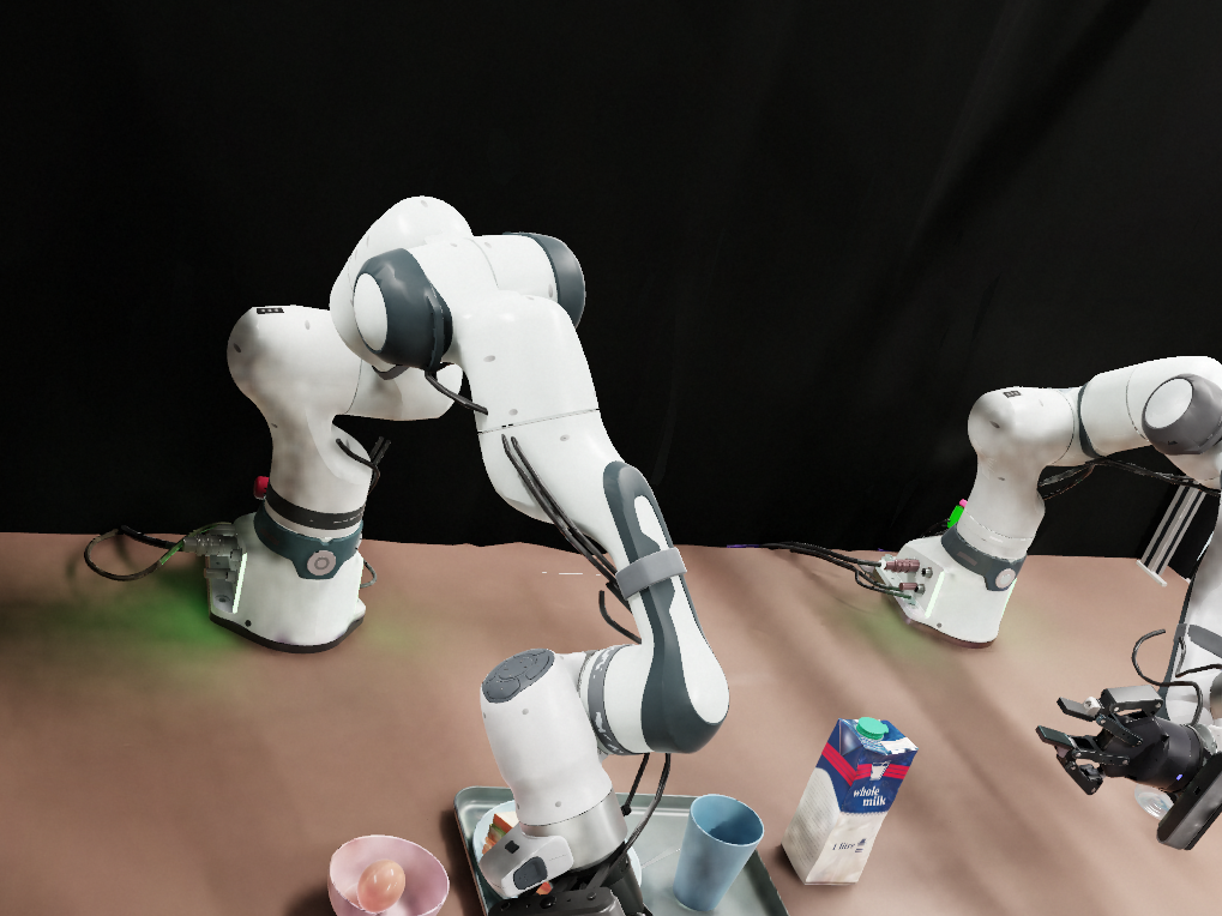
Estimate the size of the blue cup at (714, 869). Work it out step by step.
True size ≈ 12.3 cm
Edges: (705, 911), (732, 798)
Size in the image = √((732 − 705)² + (911 − 798)²) = 116 px
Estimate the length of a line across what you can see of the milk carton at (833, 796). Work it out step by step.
True size ≈ 9.6 cm
Edges: (807, 784), (883, 819)
Size in the image = √((883 − 807)² + (819 − 784)²) = 84 px
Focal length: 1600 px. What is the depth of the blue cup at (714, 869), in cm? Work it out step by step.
Distance = focal length × true size / size in the image = 1600 × 12.3 / 116 = 169.7 cm
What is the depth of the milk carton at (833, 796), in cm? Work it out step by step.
Distance = focal length × true size / size in the image = 1600 × 9.6 / 84 = 182.9 cm
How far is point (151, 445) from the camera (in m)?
1.93
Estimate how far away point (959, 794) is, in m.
2.08
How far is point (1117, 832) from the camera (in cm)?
212.1
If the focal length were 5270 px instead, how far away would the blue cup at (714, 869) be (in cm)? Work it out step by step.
Distance = focal length × true size / size in the image = 5270 × 12.3 / 116 = 558.8 cm
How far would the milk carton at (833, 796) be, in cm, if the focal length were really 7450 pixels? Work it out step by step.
Distance = focal length × true size / size in the image = 7450 × 9.6 / 84 = 851.4 cm
